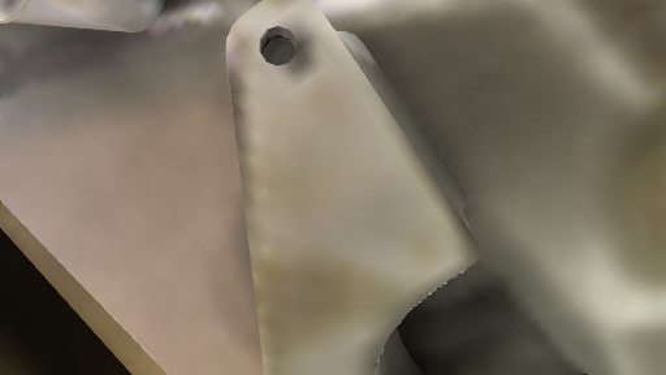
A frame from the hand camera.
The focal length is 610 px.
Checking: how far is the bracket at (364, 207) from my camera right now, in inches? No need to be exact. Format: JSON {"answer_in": 5}
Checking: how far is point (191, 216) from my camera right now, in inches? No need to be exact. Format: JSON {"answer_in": 8}
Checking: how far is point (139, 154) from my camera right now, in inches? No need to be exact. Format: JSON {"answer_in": 8}
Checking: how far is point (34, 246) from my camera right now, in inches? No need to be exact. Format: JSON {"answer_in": 43}
